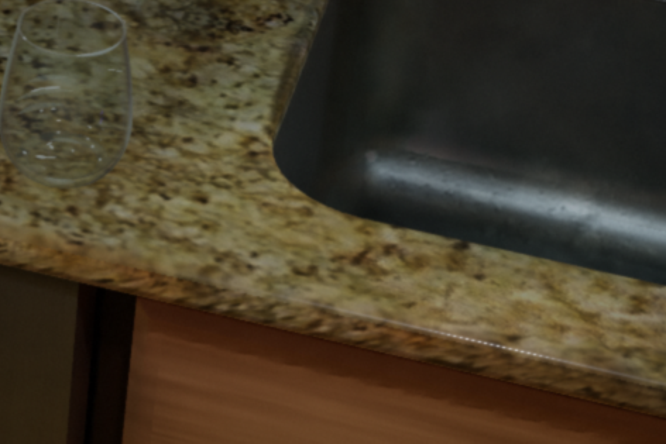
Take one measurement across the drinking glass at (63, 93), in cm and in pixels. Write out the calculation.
Physical size ≈ 8.1 cm
Edge pixels: (0, 93), (132, 93)
Size in the image = 132 − 0 = 132 px
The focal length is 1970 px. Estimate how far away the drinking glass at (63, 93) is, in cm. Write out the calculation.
Depth = focal length × physical size ÷ size in the image = 1970 × 8.1 ÷ 132 = 120.9 cm
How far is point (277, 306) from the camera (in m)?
1.176
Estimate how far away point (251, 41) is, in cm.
140.4
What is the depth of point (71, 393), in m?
1.276
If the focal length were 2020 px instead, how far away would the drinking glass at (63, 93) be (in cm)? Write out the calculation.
Depth = focal length × physical size ÷ size in the image = 2020 × 8.1 ÷ 132 = 124.0 cm
